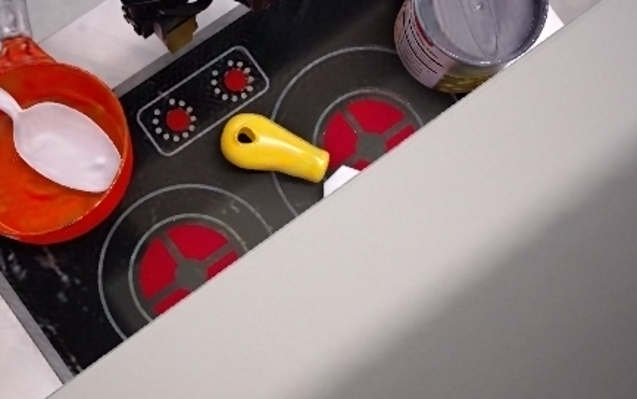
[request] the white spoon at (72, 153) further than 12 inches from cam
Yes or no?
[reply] yes
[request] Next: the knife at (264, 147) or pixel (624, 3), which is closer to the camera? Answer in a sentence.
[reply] Pixel (624, 3) is the nearer one.
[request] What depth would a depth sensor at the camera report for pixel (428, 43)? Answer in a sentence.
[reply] It's about 16.8 inches away.
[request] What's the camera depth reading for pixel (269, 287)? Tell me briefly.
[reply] About 6.7 inches from the camera.
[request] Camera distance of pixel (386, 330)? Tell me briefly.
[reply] Maybe 6.8 inches.
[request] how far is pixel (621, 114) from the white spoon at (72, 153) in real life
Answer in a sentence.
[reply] That's roughly 12.3 inches.
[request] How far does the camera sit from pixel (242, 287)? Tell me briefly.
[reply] Around 6.7 inches.
